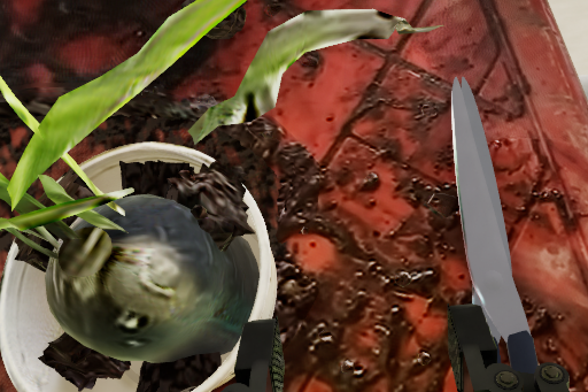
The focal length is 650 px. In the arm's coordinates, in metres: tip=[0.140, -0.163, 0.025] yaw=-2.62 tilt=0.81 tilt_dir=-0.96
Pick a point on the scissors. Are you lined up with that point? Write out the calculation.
Scissors: at (469, 130)
Where the gripper would land if lowered straight down: (387, 355)
Gap right in the image ≈ 0.047 m
Gap up in the image ≈ 0.096 m
Image right, in the arm's axes = (cos(yaw), sin(yaw)) = (cos(-2.62), sin(-2.62)) = (-0.867, -0.498)
Image up, in the arm's axes = (-sin(yaw), cos(yaw)) = (0.498, -0.867)
Move = gap right × image right + gap up × image up = 0.047 × (-0.867, -0.498) + 0.096 × (0.498, -0.867) = (0.007, -0.107) m
Target = tip + move = (0.140, -0.163) + (0.007, -0.107) = (0.147, -0.270) m
Distance to move = √(0.007² + (-0.107)²) = 0.107 m
Lined up (within 0.02 m)? 0.107 ≥ 0.02, so no
